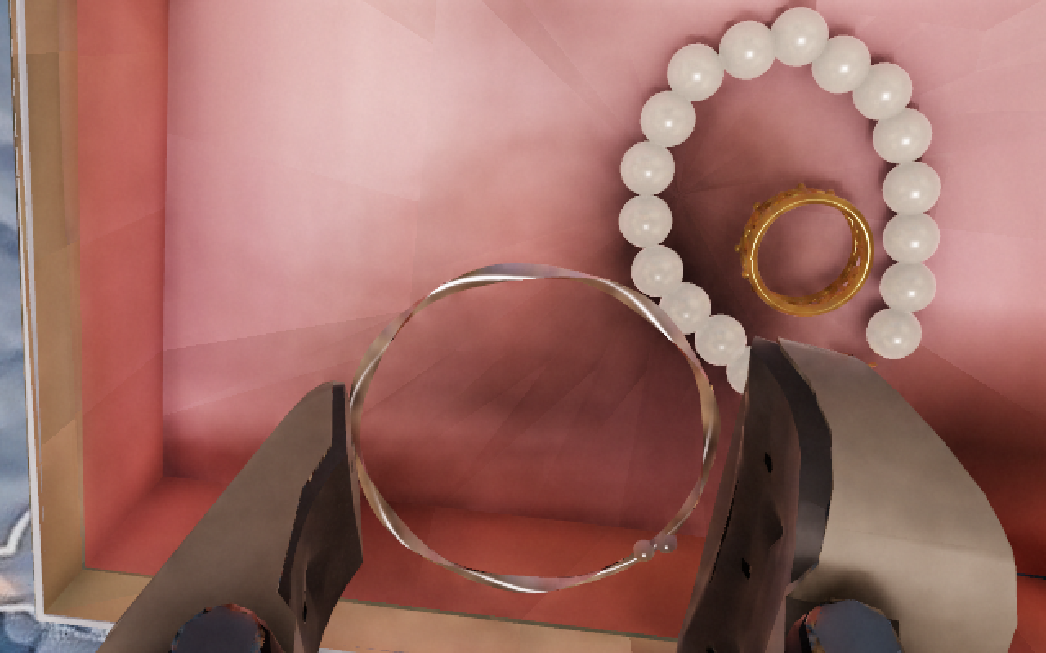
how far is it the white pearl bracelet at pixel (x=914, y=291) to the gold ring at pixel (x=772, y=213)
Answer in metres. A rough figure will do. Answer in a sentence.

The 3D distance between the white pearl bracelet at pixel (x=914, y=291) and the gold ring at pixel (x=772, y=213) comes to 0.03 m.

